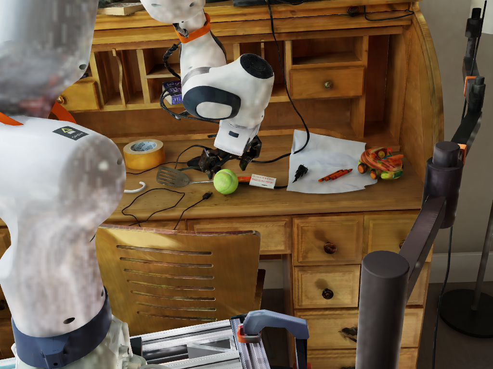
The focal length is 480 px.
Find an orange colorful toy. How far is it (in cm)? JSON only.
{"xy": [383, 165], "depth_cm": 121.2}
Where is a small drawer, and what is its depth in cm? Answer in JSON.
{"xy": [317, 84], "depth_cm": 136.2}
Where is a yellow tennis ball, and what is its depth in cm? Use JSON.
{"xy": [221, 182], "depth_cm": 118.2}
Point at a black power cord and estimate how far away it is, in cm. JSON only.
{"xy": [264, 182], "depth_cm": 123.2}
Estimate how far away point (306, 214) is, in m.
1.192
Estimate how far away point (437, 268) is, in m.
1.932
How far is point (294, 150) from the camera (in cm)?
135.5
